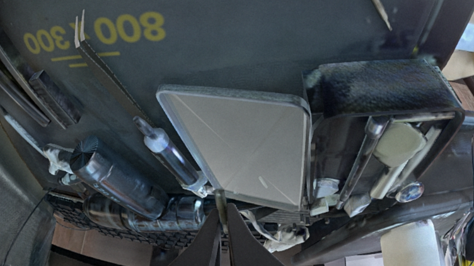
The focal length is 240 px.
How far are the fingers' ends from the dark rectangular block at pixel x=41, y=82?
[A] 129.7 cm [B] 15.2 cm [C] 31.1 cm [D] 63.5 cm
Answer:
B
